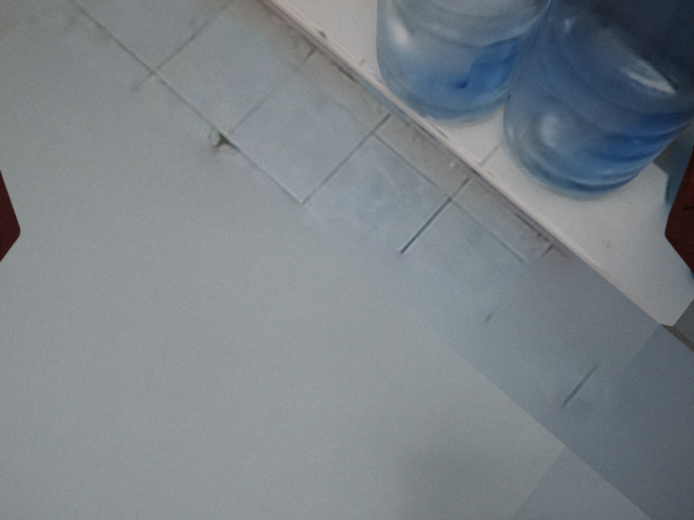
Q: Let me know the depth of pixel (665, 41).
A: 76.1 centimeters
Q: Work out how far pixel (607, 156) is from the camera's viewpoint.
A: 94.7 centimeters
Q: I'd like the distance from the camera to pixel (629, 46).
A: 77.2 centimeters
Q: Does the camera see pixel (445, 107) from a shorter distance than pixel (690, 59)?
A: nope
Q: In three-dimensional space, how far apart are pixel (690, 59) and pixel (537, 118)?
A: 24.8 centimeters
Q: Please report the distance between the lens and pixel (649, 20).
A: 75.9 centimeters
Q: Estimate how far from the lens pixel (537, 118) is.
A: 97.8 centimeters
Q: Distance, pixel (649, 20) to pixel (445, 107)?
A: 37.5 centimeters
